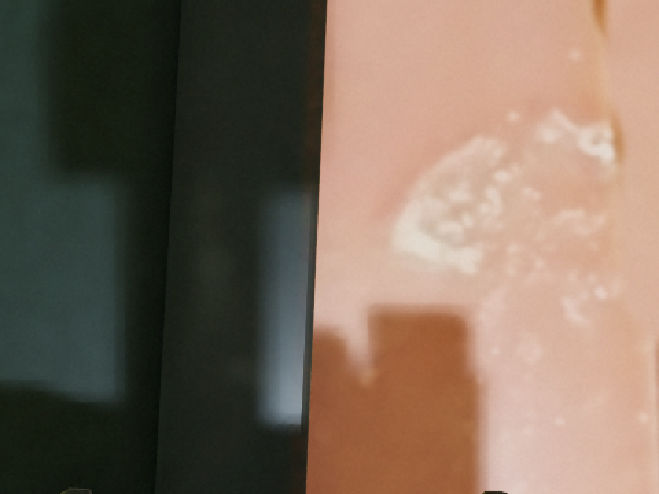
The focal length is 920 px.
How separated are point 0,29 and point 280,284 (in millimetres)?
57

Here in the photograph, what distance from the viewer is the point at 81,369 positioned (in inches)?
5.32

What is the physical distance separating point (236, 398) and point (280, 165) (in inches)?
1.34

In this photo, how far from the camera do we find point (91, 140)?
138mm

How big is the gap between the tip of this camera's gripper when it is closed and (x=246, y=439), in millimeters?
20

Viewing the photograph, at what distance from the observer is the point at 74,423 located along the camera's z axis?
0.14 m

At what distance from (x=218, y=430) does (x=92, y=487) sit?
0.070ft

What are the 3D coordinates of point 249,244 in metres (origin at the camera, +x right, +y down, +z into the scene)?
(-0.012, 0.000, 0.133)

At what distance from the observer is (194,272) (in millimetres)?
132

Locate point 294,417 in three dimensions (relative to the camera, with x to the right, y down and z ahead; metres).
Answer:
(-0.005, 0.024, 0.131)

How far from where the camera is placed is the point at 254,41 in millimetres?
135

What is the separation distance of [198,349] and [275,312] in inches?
0.48

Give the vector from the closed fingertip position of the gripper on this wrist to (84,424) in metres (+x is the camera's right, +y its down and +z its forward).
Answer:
(-0.030, -0.009, 0.021)

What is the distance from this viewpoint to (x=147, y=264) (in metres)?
0.14

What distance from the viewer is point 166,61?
139mm

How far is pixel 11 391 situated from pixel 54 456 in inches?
0.44

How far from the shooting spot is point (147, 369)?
136mm

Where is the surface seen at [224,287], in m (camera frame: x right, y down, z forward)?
(-0.015, 0.006, 0.132)

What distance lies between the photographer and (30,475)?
134mm
